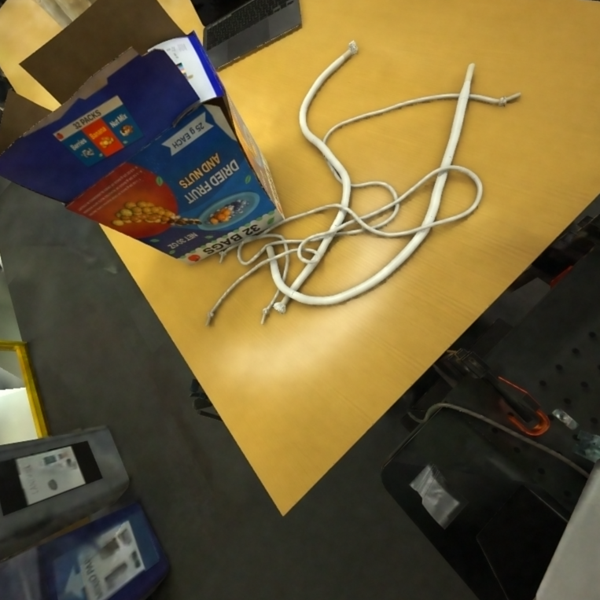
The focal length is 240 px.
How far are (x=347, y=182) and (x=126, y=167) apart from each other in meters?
0.334

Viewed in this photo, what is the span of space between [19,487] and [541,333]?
2.035 meters

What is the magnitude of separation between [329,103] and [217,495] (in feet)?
5.992

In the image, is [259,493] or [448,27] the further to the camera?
[259,493]

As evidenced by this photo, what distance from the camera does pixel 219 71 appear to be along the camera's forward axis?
2.269 feet

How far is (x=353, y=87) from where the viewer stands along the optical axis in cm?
51.3

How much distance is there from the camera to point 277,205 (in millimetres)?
472

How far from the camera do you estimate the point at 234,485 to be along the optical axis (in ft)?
4.463

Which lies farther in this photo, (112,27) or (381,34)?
(381,34)

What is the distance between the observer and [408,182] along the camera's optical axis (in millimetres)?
420

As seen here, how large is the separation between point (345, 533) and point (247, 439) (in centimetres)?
117.0

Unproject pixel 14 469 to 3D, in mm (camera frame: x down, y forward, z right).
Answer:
(833, 1201, -1407)

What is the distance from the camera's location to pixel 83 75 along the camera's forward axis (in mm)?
342

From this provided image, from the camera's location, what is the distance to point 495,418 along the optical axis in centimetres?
28.9

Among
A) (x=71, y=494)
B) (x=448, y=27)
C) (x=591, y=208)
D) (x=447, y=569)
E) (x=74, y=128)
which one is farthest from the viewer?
(x=71, y=494)

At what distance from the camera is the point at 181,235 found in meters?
0.448

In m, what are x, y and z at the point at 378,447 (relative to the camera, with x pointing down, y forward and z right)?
(0.714, 1.180, 0.379)
